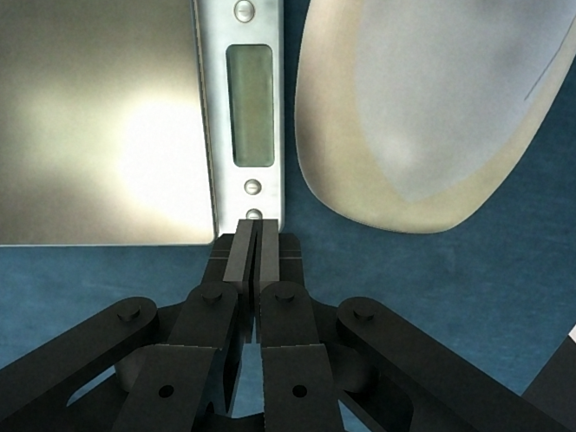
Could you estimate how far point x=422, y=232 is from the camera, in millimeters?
Approx. 113 millimeters.

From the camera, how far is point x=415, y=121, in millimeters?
Approx. 93 millimeters.

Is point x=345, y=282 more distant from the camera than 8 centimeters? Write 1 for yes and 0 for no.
1

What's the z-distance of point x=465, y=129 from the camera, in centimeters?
Approx. 9.4 centimeters.

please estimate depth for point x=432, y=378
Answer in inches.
Approx. 2.9 inches.

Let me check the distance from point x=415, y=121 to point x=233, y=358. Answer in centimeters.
Approx. 7.4 centimeters.

